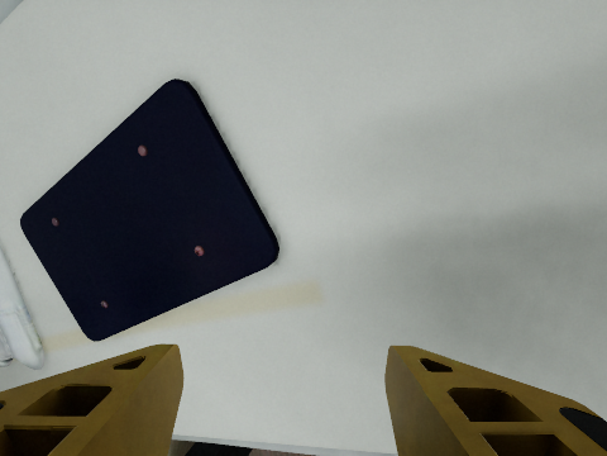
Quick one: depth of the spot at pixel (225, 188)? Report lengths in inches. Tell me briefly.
Roughly 8.5 inches from the viewpoint.
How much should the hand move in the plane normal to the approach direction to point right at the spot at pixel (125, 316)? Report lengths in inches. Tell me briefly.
Move 4.8 inches left and 4.7 inches down.
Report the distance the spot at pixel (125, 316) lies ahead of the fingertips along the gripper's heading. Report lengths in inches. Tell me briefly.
Around 6.1 inches forward.
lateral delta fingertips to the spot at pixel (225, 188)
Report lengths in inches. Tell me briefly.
For the spot at pixel (225, 188): 1.4 inches left.
